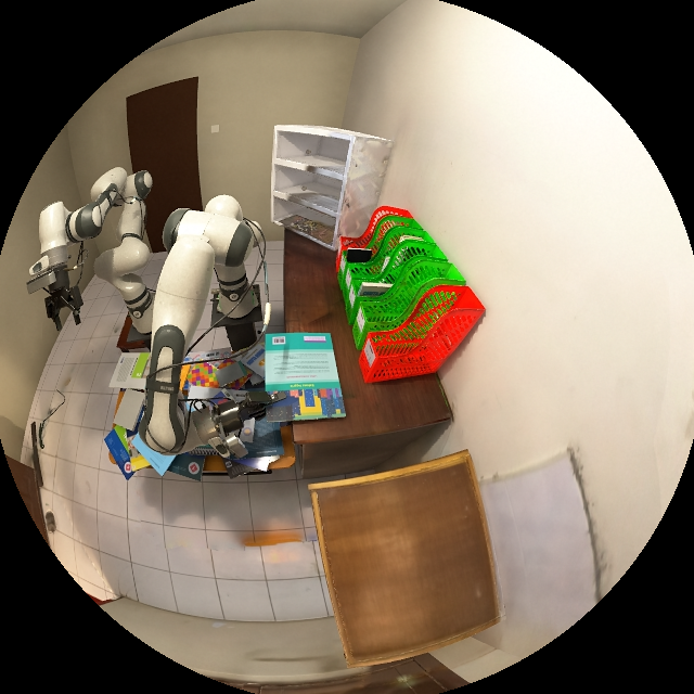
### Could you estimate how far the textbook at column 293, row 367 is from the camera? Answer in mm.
653

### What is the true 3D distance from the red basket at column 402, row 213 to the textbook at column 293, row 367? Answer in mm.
712

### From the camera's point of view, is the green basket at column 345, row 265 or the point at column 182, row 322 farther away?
green basket at column 345, row 265

